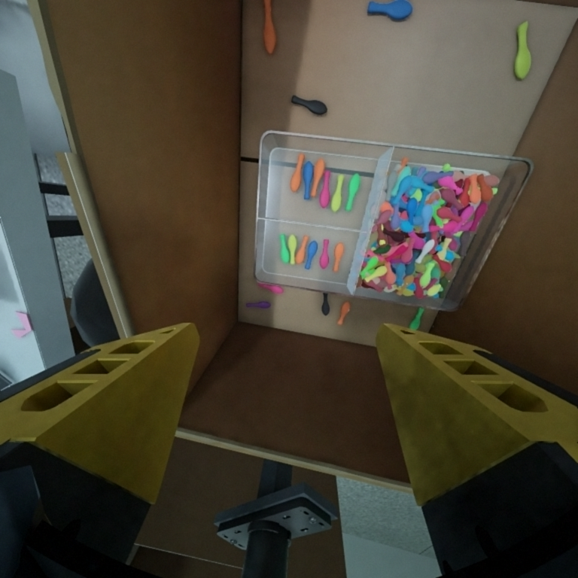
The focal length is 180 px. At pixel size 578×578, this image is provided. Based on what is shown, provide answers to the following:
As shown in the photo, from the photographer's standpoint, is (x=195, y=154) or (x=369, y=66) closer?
(x=195, y=154)

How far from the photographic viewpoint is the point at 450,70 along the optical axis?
21.8cm

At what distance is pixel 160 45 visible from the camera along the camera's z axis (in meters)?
0.13

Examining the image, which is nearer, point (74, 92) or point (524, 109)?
point (74, 92)

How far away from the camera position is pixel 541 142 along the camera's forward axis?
211mm

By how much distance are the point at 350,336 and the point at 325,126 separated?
339mm

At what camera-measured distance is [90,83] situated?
0.317 ft

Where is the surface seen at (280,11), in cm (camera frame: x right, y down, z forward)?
(-1.0, -32.3, 21.5)

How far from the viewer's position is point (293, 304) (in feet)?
1.15

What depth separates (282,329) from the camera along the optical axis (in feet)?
1.22

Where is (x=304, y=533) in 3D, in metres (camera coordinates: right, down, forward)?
(0.024, 0.377, 0.285)

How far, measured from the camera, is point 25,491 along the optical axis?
0.009 metres

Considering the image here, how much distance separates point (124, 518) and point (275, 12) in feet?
1.40

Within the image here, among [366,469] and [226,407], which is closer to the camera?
[366,469]

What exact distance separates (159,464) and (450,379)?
0.339 ft

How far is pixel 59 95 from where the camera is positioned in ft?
0.29

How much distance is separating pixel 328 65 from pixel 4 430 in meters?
0.37
